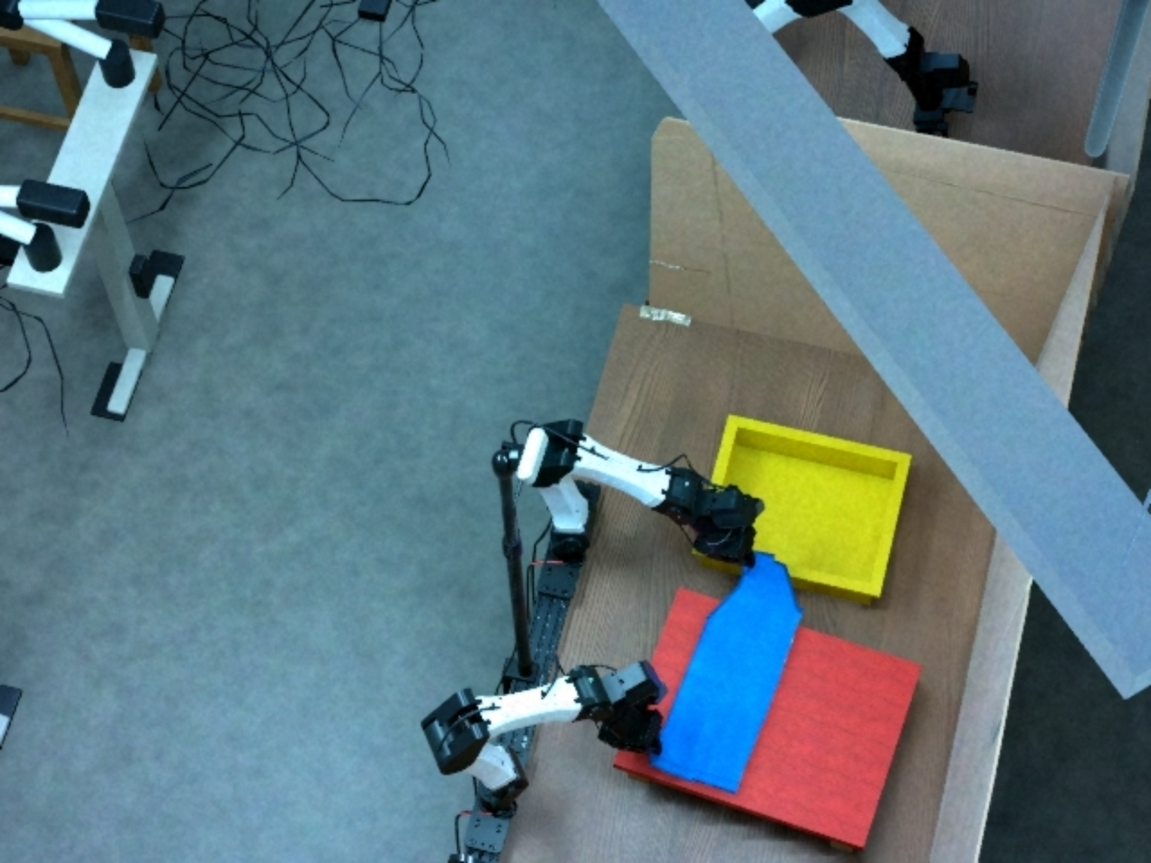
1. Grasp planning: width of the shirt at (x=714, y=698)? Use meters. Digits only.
0.16
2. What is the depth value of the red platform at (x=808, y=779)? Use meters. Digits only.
4.39
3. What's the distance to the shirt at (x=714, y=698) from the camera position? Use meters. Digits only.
4.45
